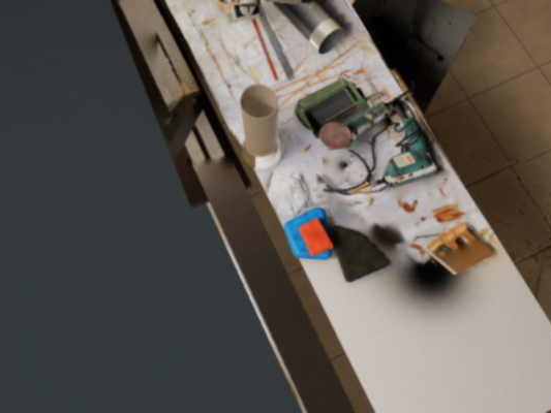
Relative to the camera, the gray pipe at (308, 19) sits at a depth of 5.9 feet.
Relative to the camera, the teal power drill at (401, 167) sits at a depth of 5.5 feet.
Relative to the camera, the spot at pixel (322, 14) sits at a depth of 5.9 feet.
